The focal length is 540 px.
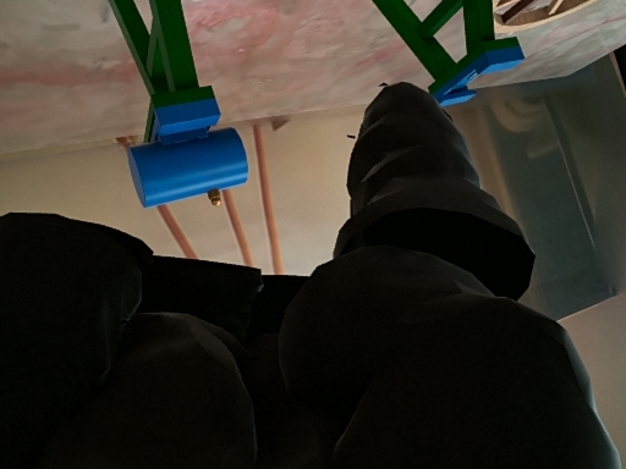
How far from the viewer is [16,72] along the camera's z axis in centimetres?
38.5

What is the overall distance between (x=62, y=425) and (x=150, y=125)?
0.201 m

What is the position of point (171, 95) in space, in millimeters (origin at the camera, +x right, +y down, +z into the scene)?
(-56, -55, 216)

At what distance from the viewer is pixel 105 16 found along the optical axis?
0.355 metres

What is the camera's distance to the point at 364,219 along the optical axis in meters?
0.065

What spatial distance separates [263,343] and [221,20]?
0.382 meters

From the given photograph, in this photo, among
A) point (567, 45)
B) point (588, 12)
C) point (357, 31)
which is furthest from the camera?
point (567, 45)

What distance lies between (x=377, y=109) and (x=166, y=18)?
158mm

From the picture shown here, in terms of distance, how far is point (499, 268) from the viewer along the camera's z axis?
7.7 cm

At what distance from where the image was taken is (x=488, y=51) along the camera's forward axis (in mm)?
280

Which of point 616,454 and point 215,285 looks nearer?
point 616,454

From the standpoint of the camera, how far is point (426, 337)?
4.9cm

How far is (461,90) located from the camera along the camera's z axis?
1.083 feet

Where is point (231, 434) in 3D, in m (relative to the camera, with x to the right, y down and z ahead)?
(-0.007, 0.017, 0.047)

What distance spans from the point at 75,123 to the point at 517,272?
50.2 centimetres

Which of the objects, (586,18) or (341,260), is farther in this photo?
(586,18)

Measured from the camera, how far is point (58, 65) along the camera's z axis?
1.290ft
